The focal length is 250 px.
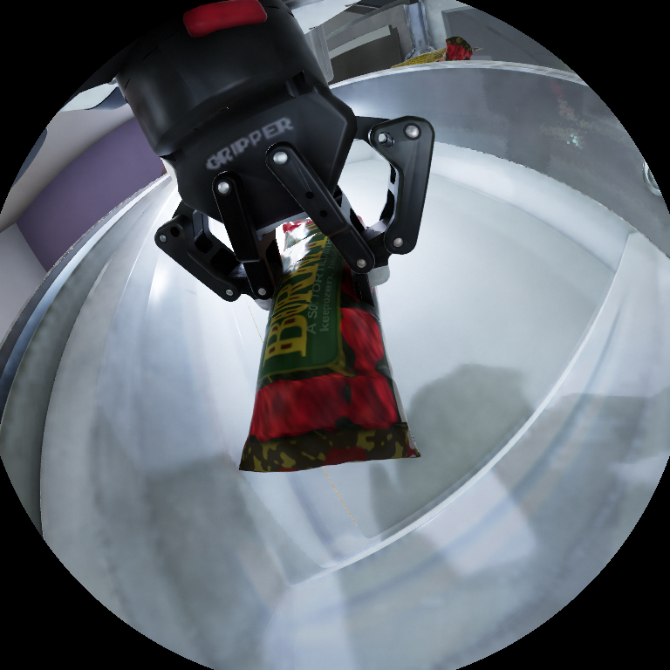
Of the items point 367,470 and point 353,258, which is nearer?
point 353,258

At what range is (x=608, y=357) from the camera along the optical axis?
0.210 feet

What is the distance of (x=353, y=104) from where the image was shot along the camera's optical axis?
0.509ft

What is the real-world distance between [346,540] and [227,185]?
0.188 m

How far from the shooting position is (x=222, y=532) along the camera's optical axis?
0.057 metres

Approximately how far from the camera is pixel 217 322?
0.184 m

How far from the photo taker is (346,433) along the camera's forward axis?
9.4 centimetres

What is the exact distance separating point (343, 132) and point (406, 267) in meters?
0.195

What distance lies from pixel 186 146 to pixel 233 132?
0.066 feet

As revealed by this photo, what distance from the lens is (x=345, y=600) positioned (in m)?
0.042

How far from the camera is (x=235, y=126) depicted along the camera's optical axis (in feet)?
0.206

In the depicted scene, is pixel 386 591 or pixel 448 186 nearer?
pixel 386 591

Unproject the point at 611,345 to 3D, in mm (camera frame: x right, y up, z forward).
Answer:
(141, -5, 67)

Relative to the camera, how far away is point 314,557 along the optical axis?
85mm

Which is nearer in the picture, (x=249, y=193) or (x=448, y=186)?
(x=249, y=193)

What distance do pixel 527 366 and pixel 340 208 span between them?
0.181m

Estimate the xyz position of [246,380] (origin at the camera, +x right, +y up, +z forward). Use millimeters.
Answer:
(-68, -35, 179)

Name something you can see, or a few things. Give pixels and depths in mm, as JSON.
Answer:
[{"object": "burrito packet", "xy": [332, 393], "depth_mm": 95}]
